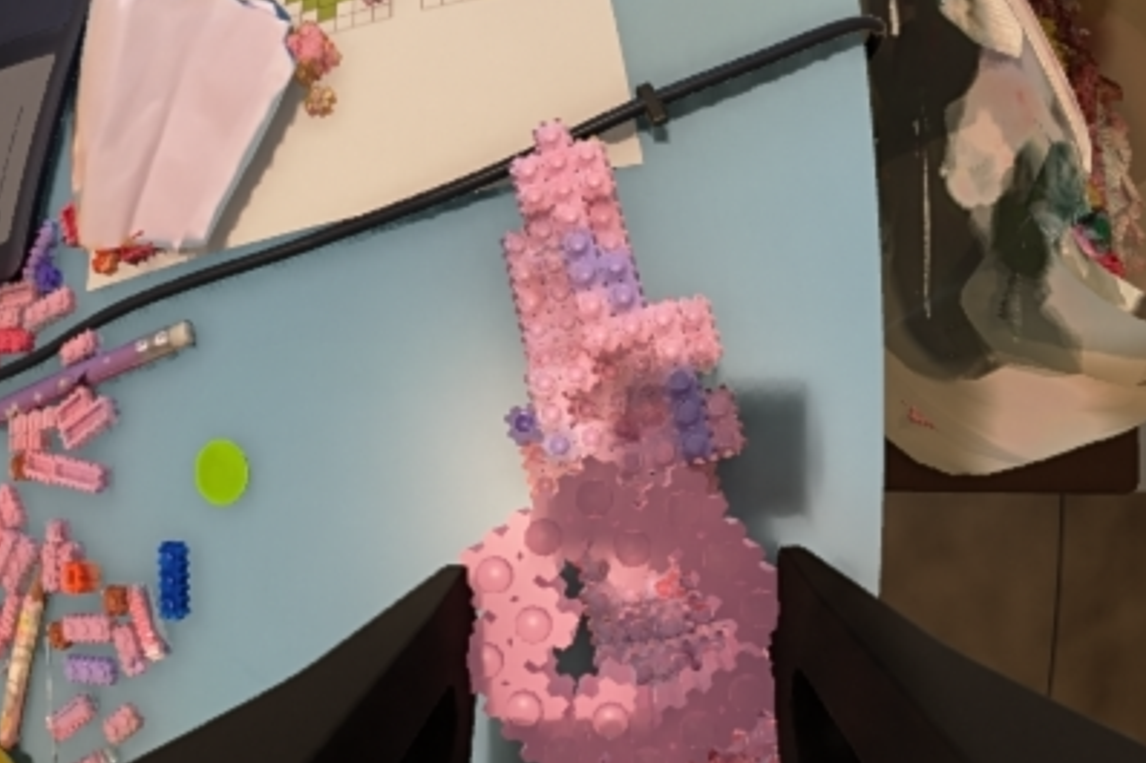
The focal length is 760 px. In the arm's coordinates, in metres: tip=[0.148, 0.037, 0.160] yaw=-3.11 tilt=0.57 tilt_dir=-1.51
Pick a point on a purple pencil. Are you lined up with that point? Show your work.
Purple pencil: pixel (128, 361)
Going straight down, the gripper lands at: (631, 547)
Gap right in the image ≈ -0.157 m
Gap up in the image ≈ 0.051 m
Image right, in the arm's axes = (cos(yaw), sin(yaw)) = (cos(-3.11), sin(-3.11)) = (-1.000, -0.032)
Image up, in the arm's axes = (-sin(yaw), cos(yaw)) = (0.032, -1.000)
Move = gap right · image right + gap up · image up = -0.157 · (-1.000, -0.032) + 0.051 · (0.032, -1.000) = (0.159, -0.046) m
New position = tip + move = (0.148, 0.037) + (0.159, -0.046) = (0.307, -0.009) m
Distance to move = √(0.159² + (-0.046)²) = 0.166 m
Lined up (within 0.02 m)? 0.166 ≥ 0.02, so no
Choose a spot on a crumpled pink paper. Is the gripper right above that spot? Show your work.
Crumpled pink paper: pixel (162, 64)
Going straight down, the gripper lands at: (631, 547)
Gap right in the image ≈ -0.154 m
Gap up in the image ≈ 0.149 m
Image right, in the arm's axes = (cos(yaw), sin(yaw)) = (cos(-3.11), sin(-3.11)) = (-1.000, -0.032)
Image up, in the arm's axes = (-sin(yaw), cos(yaw)) = (0.032, -1.000)
Move = gap right · image right + gap up · image up = -0.154 · (-1.000, -0.032) + 0.149 · (0.032, -1.000) = (0.159, -0.144) m
New position = tip + move = (0.148, 0.037) + (0.159, -0.144) = (0.307, -0.107) m
Distance to move = √(0.159² + (-0.144)²) = 0.215 m
Lined up (within 0.02 m)? 0.215 ≥ 0.02, so no
